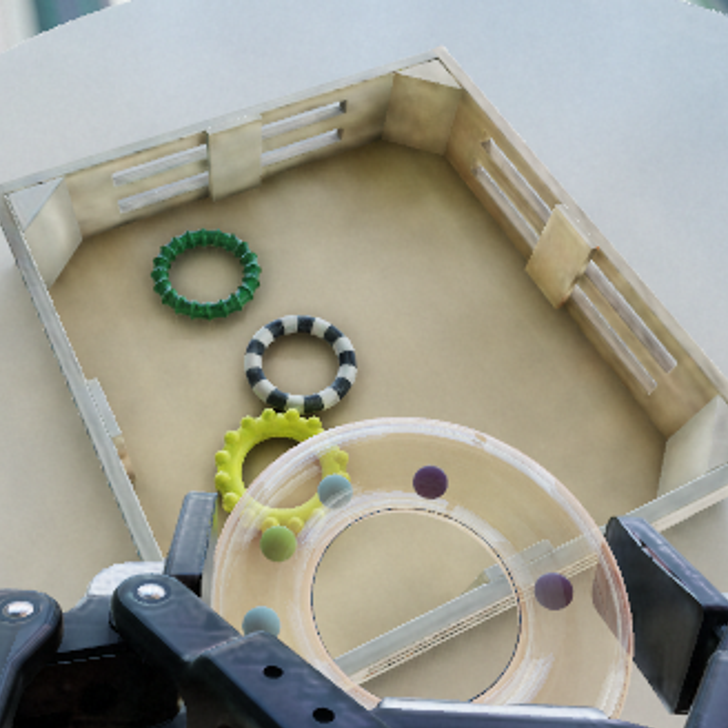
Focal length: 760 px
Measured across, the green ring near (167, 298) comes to 0.060 m.
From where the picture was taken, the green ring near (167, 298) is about 0.420 m away.
